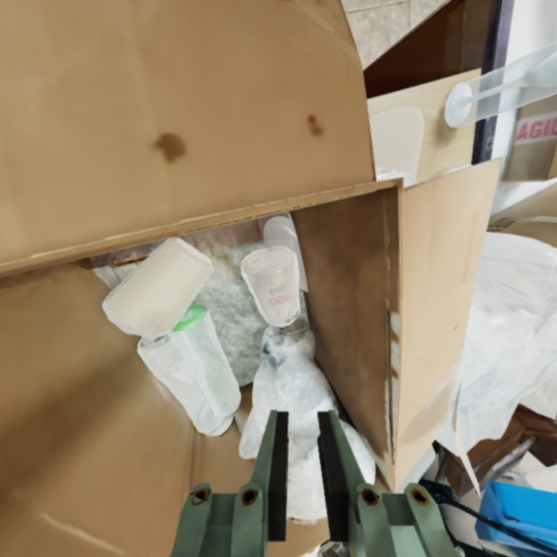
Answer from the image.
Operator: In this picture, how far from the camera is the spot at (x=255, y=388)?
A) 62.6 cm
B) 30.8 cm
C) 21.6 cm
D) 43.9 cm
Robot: B
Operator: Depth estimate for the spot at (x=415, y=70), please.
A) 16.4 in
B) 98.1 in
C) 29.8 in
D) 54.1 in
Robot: A
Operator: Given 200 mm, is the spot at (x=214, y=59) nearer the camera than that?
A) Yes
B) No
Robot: A
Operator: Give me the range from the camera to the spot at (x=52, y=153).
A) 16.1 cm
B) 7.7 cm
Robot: B
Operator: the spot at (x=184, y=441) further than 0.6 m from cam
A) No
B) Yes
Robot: A
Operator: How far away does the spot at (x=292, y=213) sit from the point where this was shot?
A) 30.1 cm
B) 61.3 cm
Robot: A
